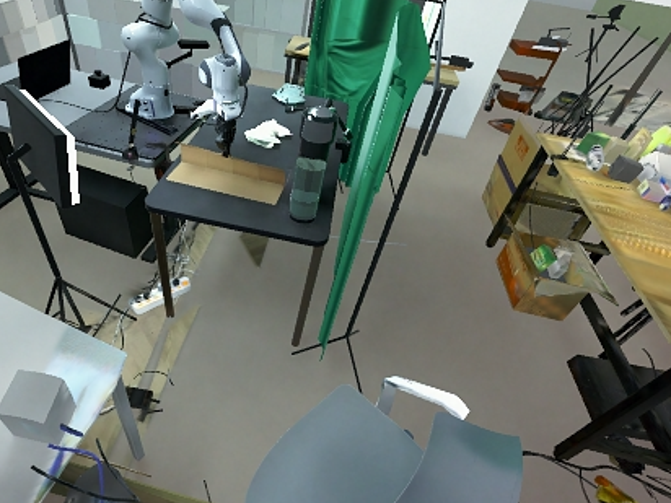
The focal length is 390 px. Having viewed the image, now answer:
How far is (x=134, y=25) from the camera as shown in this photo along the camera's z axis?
146.6 centimetres

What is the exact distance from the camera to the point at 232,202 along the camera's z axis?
1453 mm

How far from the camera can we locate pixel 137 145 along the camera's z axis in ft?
5.217

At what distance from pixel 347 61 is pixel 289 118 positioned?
634mm

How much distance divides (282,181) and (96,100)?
3.729 ft

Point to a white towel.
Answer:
(258, 134)

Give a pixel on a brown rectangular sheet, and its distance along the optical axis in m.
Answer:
[240, 178], 1.576 m

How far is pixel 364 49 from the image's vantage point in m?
2.340

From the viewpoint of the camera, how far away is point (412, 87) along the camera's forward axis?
234.0cm

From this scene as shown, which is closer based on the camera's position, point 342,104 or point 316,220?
point 316,220

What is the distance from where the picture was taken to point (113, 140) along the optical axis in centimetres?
158.3

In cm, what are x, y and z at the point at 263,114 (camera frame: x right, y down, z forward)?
(-38.5, -72.9, 204.1)

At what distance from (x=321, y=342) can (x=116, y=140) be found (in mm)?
1271

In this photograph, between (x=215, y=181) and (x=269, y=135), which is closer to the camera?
(x=215, y=181)

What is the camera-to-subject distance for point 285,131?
1921 millimetres

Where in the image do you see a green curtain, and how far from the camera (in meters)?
[367, 188], 1.256 meters

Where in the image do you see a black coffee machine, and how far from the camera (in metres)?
(311, 142), 1.301 metres

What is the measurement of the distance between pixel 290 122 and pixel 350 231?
36.48 inches

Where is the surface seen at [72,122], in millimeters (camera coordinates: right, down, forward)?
(-1180, -580, 1628)

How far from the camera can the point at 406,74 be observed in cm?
229.5

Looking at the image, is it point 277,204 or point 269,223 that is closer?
point 269,223
